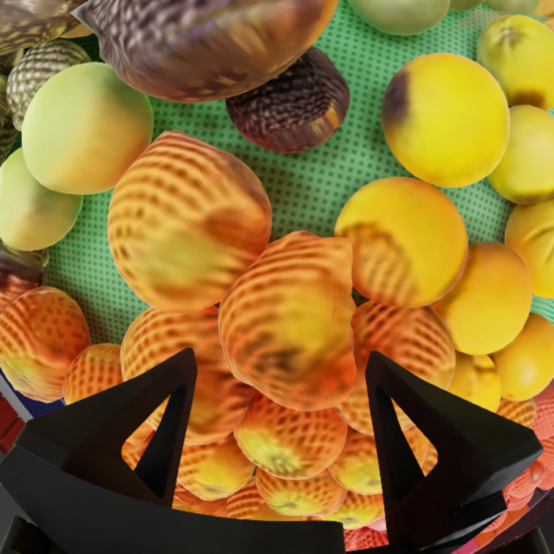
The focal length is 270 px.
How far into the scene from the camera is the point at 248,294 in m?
0.108

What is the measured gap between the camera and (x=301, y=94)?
10.0cm

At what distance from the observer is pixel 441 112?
0.090m

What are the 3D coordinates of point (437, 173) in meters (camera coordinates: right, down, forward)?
(0.082, -0.053, 0.116)

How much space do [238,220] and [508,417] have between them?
0.283 meters

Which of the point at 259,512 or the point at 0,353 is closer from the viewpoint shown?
the point at 0,353

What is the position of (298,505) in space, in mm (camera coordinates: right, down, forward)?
(18, 191, 171)

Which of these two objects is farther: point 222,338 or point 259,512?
point 259,512

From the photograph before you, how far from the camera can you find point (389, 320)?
133 mm

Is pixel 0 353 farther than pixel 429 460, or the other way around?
pixel 429 460

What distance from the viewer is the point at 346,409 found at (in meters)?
0.145

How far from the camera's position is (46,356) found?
137 millimetres

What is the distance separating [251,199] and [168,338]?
0.267 feet

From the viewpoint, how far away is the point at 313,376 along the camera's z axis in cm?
10.6

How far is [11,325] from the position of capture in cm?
12.8

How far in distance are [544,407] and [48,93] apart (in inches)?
20.69

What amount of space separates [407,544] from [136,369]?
0.486ft

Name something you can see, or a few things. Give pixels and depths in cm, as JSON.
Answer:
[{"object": "orange", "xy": [308, 356], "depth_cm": 10.6}, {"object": "round yellow fruit", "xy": [447, 116], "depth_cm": 9.0}]
